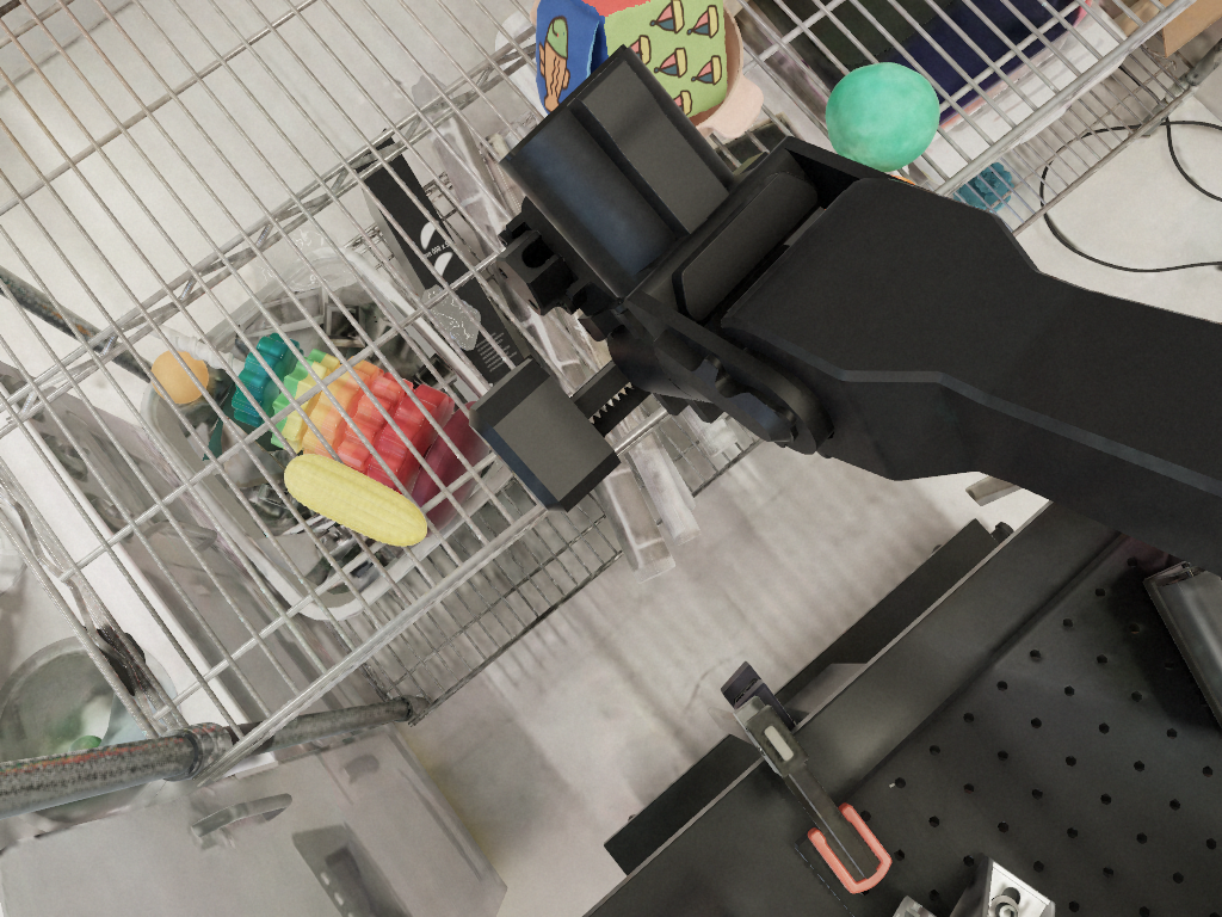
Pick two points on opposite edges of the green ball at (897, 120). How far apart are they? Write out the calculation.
True size ≈ 6.9 cm
Edges: (830, 94), (934, 135)
Size in the image = √((934 - 830)² + (135 - 94)²) = 112 px
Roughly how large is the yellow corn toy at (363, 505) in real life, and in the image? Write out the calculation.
True size ≈ 9.2 cm
Edges: (286, 466), (425, 536)
Size in the image = √((425 - 286)² + (536 - 466)²) = 156 px
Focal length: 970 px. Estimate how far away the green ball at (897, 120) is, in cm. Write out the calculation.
Distance from the camera = focal length · true size / size in the image = 970 · 6.9 / 112 = 59.8 cm
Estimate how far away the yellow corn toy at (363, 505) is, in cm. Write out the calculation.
Distance from the camera = focal length · true size / size in the image = 970 · 9.2 / 156 = 57.2 cm
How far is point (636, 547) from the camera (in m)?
1.122
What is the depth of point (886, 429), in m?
0.251
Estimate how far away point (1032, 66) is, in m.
0.655
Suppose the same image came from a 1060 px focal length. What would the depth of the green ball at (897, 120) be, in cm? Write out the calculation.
Distance from the camera = focal length · true size / size in the image = 1060 · 6.9 / 112 = 65.3 cm
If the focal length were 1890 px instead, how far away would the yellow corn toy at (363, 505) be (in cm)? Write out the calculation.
Distance from the camera = focal length · true size / size in the image = 1890 · 9.2 / 156 = 111.5 cm
